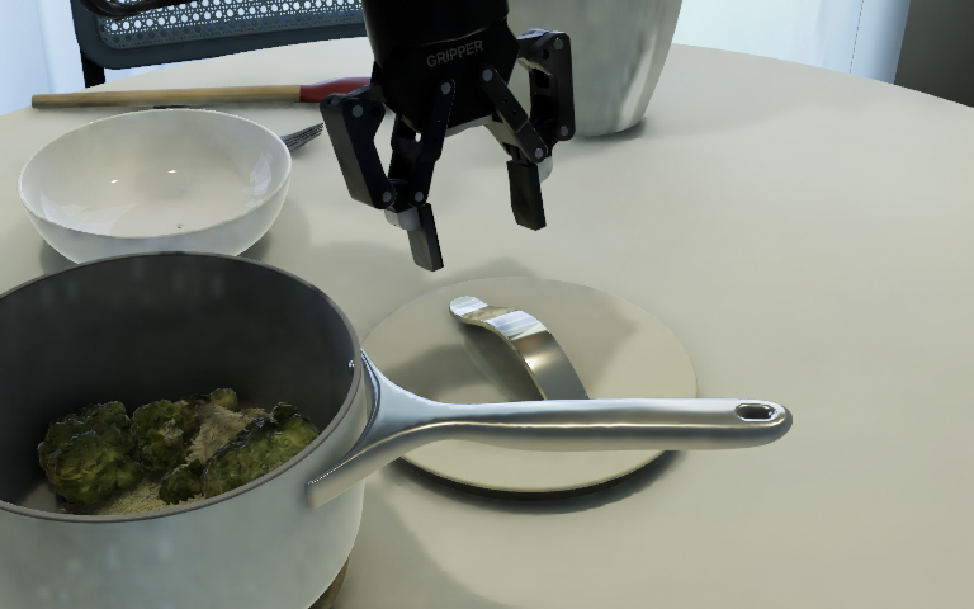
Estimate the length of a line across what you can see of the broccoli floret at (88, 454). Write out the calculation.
True size ≈ 5.0 cm
Edge pixels: (77, 413), (101, 501)
Size in pixels = √((101 - 77)² + (501 - 413)²) = 91 px
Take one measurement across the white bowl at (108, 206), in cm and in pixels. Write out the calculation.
True size ≈ 17.9 cm
Edge pixels: (17, 191), (290, 178)
Size in pixels = √((290 - 17)² + (191 - 178)²) = 273 px
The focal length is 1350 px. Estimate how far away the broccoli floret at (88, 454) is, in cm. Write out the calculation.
Depth = focal length × true size / size in pixels = 1350 × 5.0 / 91 = 74.2 cm
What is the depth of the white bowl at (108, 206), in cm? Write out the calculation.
Depth = focal length × true size / size in pixels = 1350 × 17.9 / 273 = 88.5 cm
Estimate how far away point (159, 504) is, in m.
0.68
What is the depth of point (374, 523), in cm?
70.6
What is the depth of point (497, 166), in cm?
102.9
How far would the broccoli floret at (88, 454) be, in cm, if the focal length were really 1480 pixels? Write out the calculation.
Depth = focal length × true size / size in pixels = 1480 × 5.0 / 91 = 81.3 cm
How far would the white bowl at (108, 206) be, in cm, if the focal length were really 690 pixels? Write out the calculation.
Depth = focal length × true size / size in pixels = 690 × 17.9 / 273 = 45.2 cm
